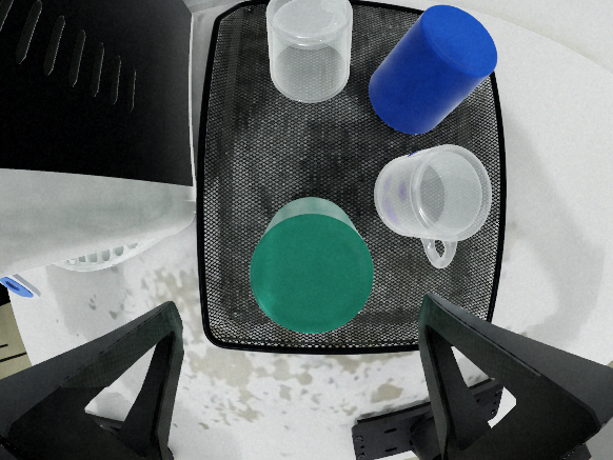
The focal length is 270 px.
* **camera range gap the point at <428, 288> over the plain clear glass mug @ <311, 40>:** 108 millimeters.
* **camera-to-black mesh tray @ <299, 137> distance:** 225 millimeters.
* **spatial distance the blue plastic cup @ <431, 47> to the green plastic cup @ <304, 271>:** 141 millimeters.
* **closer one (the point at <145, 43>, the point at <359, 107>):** The point at <145, 43>.
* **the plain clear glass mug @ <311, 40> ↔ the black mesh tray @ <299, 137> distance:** 98 millimeters.
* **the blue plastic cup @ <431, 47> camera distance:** 116 millimeters.
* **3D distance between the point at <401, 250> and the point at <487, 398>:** 232 millimeters.
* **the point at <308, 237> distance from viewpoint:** 118 millimeters.
